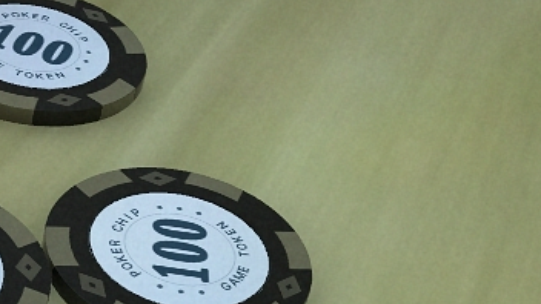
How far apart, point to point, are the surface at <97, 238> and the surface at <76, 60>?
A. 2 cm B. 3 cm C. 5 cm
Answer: C
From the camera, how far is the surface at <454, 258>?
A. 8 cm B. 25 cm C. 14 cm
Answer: B
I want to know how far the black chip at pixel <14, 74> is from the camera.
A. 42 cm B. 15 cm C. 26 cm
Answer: C
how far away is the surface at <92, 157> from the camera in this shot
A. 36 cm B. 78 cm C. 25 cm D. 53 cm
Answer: C
